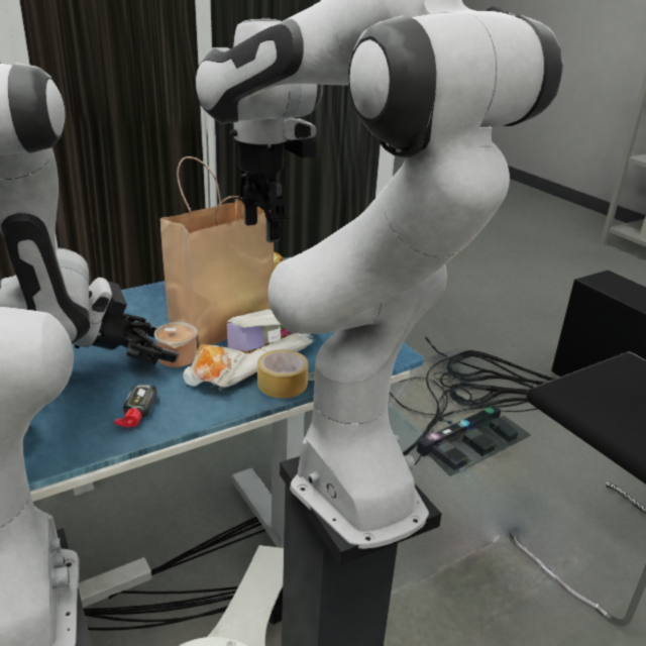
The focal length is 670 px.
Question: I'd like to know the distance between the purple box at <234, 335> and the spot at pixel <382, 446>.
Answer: 0.49 metres

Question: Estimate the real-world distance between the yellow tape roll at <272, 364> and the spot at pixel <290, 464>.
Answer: 0.30 metres

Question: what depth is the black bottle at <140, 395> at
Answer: 1.21 metres

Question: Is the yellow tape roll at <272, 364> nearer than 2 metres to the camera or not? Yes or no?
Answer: yes

